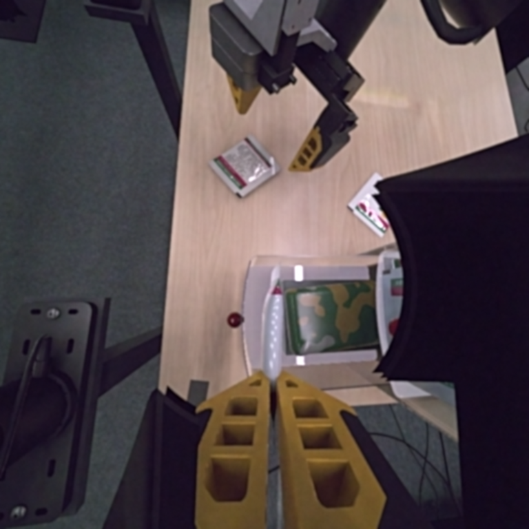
Question: Give the along-axis distance from the fingertip plane to the camouflage container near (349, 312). Roughly is fine.
Answer: Approx. 9 cm

Question: Quick one: lateral offset from the jaws to the camouflage container? Roughly is fine.
Answer: Right by 8 cm

